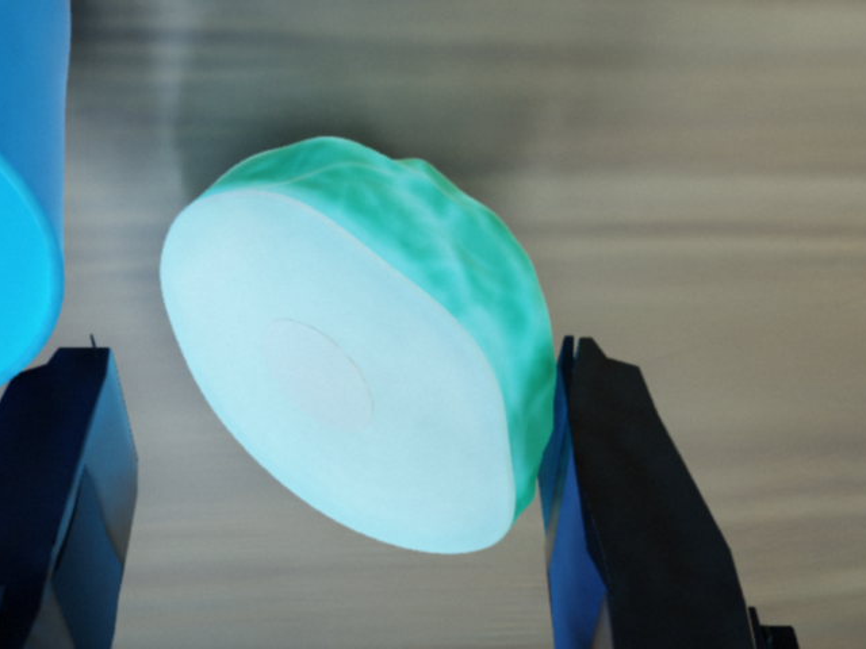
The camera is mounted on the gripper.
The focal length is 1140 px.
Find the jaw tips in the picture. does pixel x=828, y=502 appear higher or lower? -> Lower.
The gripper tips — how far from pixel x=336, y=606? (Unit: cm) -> 11.6
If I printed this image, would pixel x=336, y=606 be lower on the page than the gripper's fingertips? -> Yes.
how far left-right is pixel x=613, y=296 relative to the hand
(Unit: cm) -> right: 4.3
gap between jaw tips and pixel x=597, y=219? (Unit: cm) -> 5.4
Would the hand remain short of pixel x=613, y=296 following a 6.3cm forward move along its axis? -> No.
